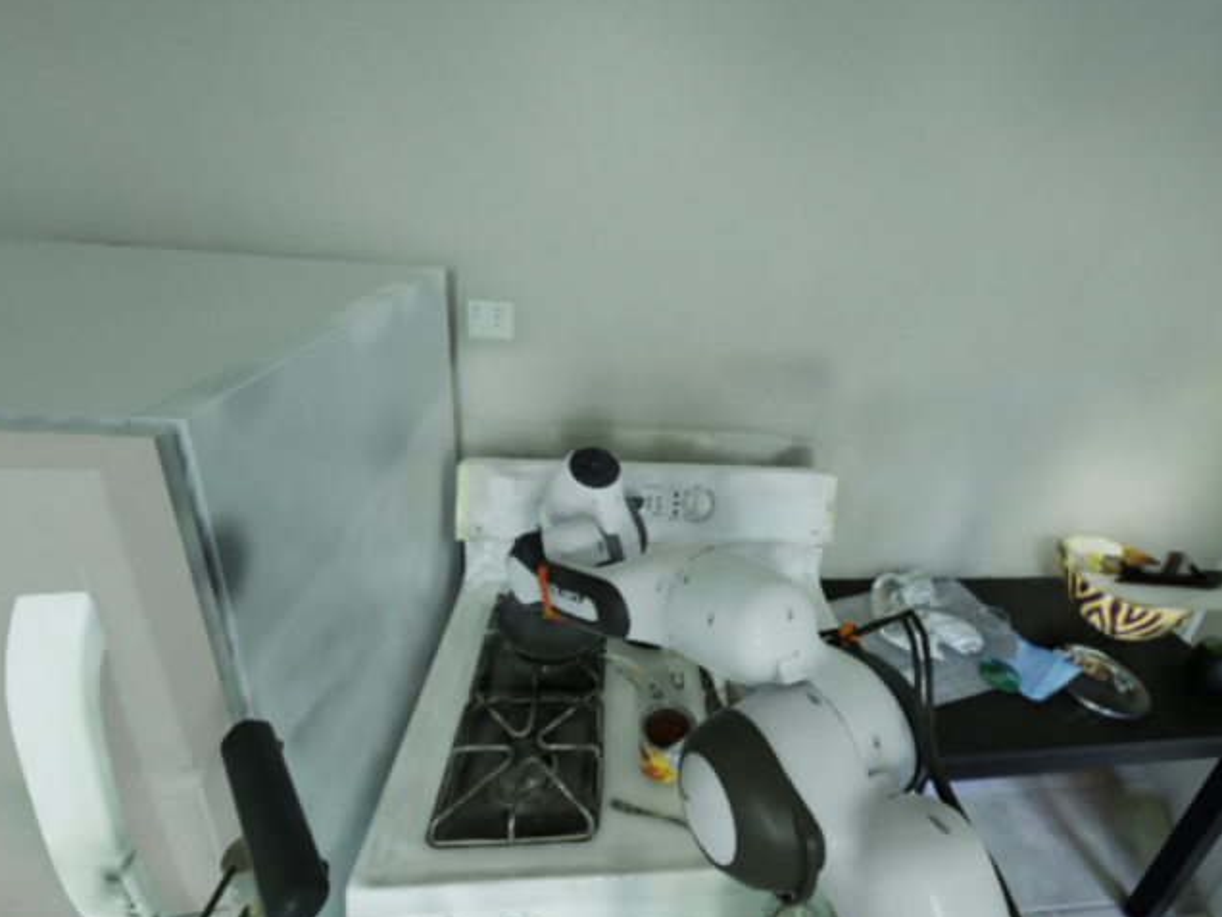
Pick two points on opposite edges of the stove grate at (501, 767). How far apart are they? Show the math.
Actual span ≈ 22.5 cm
Edge pixels: (445, 767), (602, 767)
Apparent span = 602 - 445 = 157 px
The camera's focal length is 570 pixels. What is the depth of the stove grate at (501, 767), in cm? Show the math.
Depth = focal length · actual span / apparent span = 570 · 22.5 / 157 = 81.7 cm
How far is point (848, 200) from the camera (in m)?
1.197
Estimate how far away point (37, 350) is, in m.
0.520
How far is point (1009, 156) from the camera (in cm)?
120.4
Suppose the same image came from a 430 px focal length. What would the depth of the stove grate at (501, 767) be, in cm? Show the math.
Depth = focal length · actual span / apparent span = 430 · 22.5 / 157 = 61.6 cm
